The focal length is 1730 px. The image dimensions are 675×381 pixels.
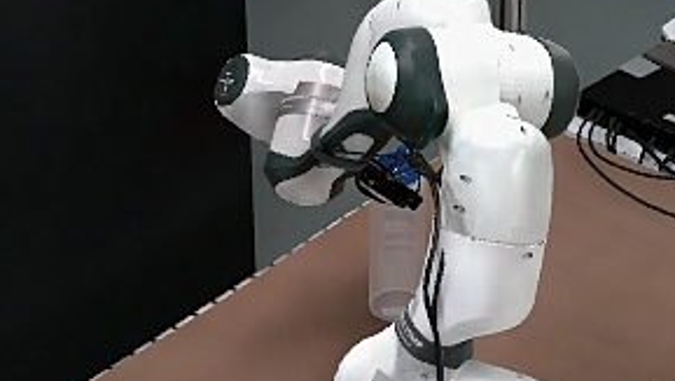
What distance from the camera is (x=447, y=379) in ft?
5.533

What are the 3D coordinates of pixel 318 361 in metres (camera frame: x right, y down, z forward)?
(-0.025, 0.232, 2.357)

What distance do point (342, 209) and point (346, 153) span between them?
6.660 ft

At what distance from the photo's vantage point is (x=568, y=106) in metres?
1.714

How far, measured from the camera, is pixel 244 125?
2.107 m

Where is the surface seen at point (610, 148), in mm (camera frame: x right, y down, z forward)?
(439, -68, 2790)

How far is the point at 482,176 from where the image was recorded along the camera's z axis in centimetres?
162.2

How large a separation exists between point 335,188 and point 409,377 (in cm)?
39.6

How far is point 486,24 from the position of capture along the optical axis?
176.7 cm

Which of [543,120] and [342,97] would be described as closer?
[543,120]

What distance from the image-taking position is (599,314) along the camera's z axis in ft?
7.991

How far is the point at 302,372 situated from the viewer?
91.99 inches

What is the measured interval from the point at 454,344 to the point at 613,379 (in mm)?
691

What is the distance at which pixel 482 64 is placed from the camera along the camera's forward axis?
1671mm

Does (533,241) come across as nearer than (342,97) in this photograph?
Yes

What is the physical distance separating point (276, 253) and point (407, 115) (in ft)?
7.142

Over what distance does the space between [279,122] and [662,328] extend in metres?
0.682

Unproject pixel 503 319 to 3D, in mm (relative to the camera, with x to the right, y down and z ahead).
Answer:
(158, 122, 1651)

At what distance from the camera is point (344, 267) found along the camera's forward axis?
99.78 inches

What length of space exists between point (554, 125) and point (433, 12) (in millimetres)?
168
